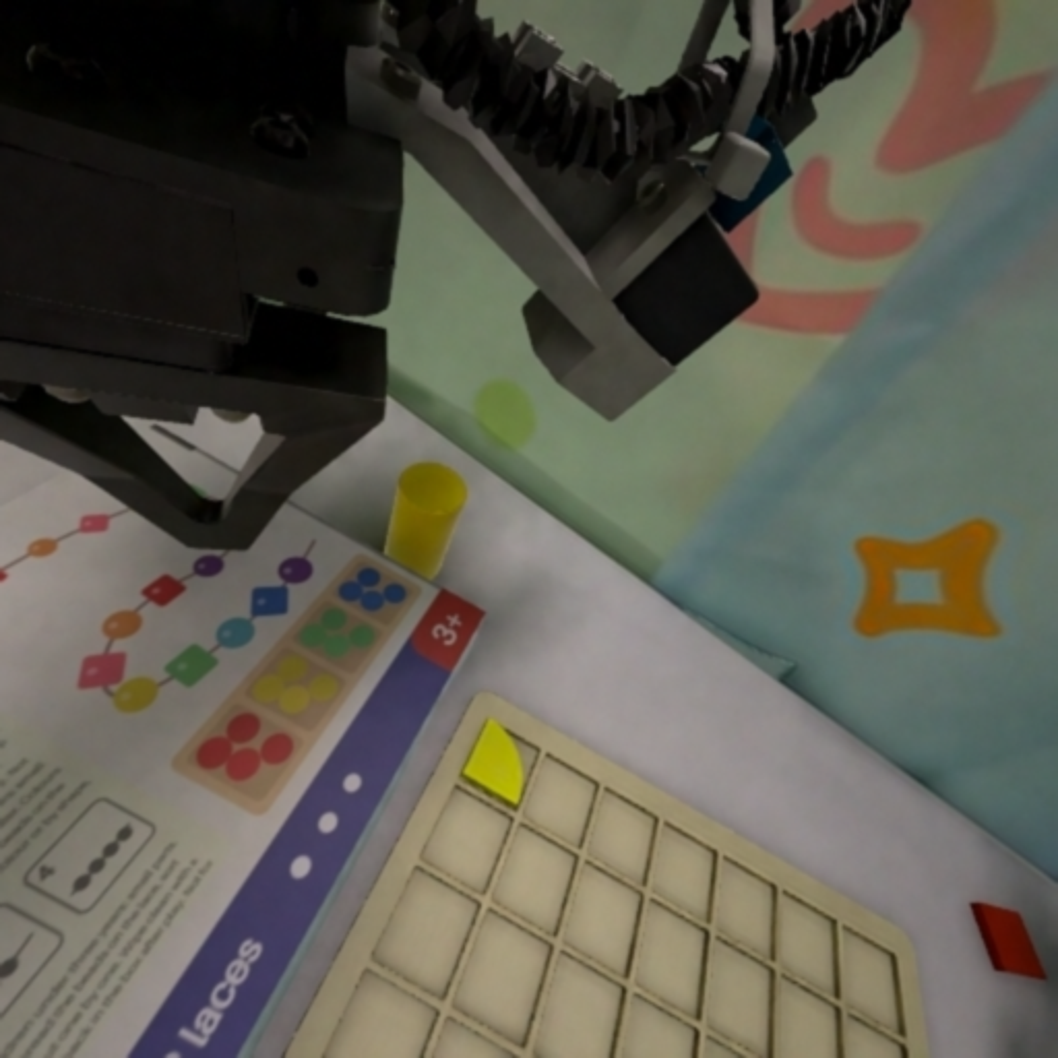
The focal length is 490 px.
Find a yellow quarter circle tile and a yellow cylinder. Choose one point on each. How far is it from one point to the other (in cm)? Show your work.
Yellow quarter circle tile: at (490, 751), depth ~ 19.7 cm
Yellow cylinder: at (424, 519), depth ~ 20.2 cm
Gap across the image ~ 9.8 cm
Depth gap = 20.2 - 19.7 = 0.5 cm
Distance = sqrt(gap across the image**2 + depth gap**2) = sqrt(9.8**2 + 0.5**2) = 9.8 cm
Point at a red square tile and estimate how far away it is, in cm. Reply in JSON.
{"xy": [1003, 955], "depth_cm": 22.2}
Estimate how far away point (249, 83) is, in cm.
6.2
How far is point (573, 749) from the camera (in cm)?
21.1
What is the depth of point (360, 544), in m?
0.21
